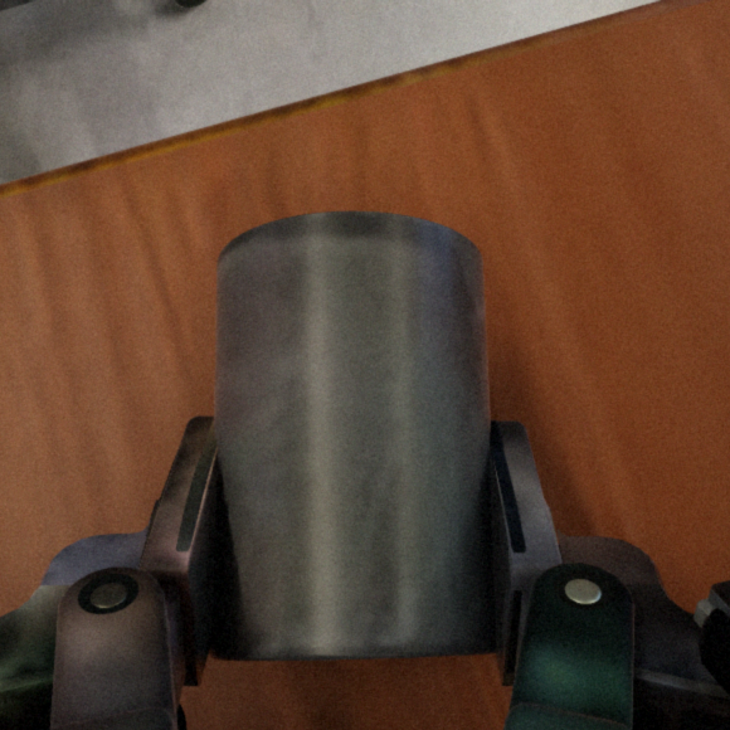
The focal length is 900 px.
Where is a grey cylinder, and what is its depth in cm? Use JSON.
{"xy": [378, 434], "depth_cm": 12.0}
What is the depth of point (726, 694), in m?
0.10
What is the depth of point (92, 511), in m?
0.18
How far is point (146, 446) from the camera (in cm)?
18.0
